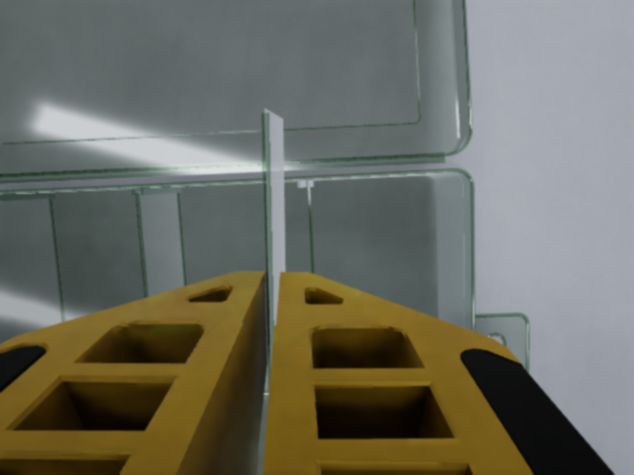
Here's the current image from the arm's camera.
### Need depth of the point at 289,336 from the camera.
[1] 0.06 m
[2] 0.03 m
1

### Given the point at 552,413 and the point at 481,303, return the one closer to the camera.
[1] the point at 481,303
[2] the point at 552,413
2

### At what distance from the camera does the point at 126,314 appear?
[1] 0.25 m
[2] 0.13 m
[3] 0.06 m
3

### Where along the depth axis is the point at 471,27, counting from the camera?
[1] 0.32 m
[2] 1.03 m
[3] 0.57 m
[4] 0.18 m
4

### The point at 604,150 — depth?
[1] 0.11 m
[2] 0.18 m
2

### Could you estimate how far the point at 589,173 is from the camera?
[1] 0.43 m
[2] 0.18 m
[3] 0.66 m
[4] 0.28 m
2

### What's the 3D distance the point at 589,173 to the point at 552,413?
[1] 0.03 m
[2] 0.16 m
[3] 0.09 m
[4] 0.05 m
2

